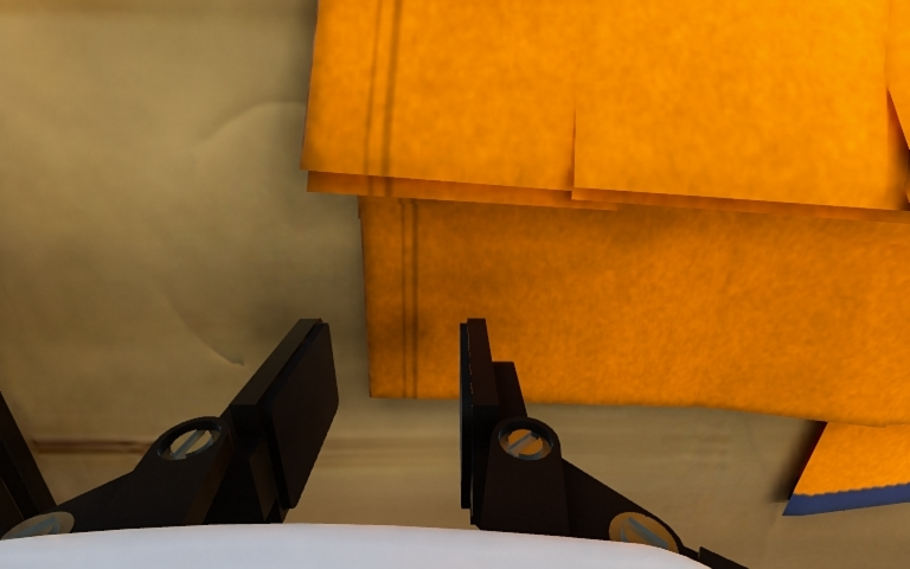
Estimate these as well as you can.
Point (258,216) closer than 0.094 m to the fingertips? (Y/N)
Y

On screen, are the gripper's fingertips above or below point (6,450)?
above

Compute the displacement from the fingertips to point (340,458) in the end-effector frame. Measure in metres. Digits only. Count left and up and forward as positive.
0.035, -0.074, 0.036

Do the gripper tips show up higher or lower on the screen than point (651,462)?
higher

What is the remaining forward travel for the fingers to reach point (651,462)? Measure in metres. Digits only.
0.038

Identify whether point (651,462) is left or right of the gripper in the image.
right

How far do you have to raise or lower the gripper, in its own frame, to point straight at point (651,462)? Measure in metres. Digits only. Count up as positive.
-0.080

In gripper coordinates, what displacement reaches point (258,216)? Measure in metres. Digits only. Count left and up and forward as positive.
0.051, 0.036, 0.035

